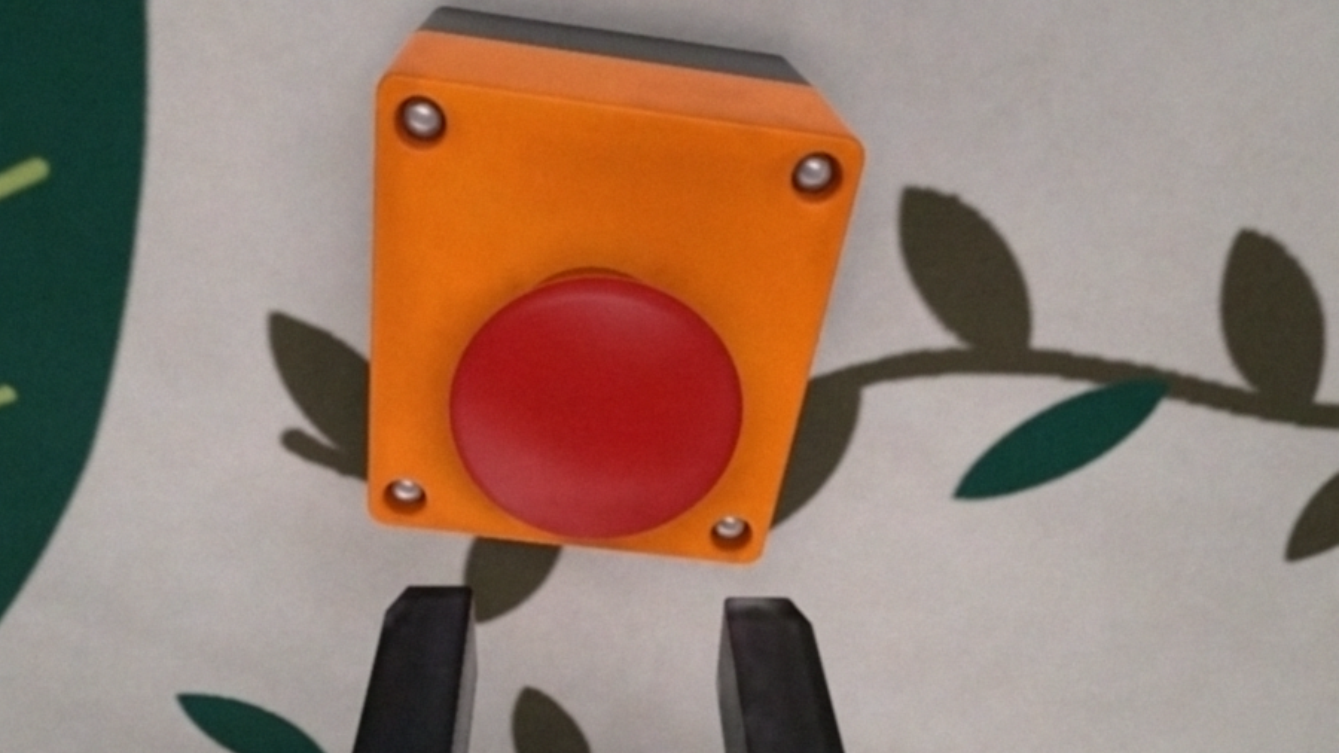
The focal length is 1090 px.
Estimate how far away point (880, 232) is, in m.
0.228
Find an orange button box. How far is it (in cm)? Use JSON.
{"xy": [683, 307], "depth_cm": 14.9}
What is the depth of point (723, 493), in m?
0.191
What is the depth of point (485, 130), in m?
0.157
